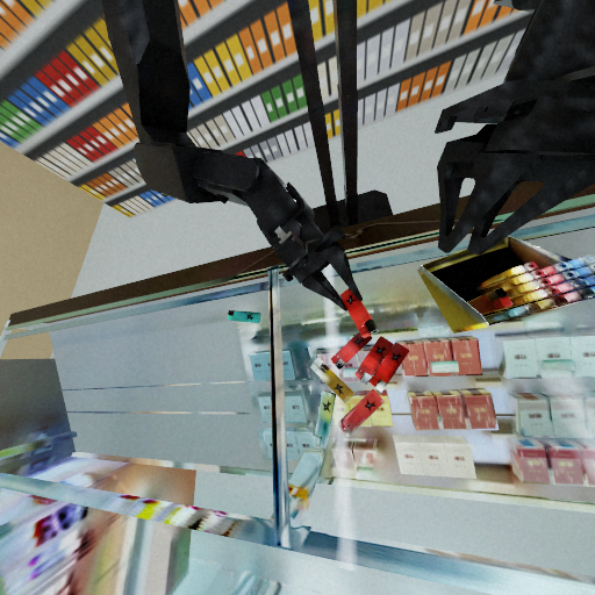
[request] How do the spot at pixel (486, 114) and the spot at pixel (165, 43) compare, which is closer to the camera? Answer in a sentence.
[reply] The spot at pixel (486, 114) sits closer.
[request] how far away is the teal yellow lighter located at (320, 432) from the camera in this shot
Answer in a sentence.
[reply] It's roughly 28.9 centimetres from the lens.
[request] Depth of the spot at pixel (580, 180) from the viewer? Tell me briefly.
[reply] Approximately 11.5 centimetres.
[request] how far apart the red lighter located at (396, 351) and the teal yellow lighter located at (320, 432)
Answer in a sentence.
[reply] It's about 18.1 centimetres.
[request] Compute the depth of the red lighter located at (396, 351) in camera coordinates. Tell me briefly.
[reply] 29.0 centimetres from the camera.
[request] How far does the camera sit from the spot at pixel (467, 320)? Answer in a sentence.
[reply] I'd say 23.9 centimetres.
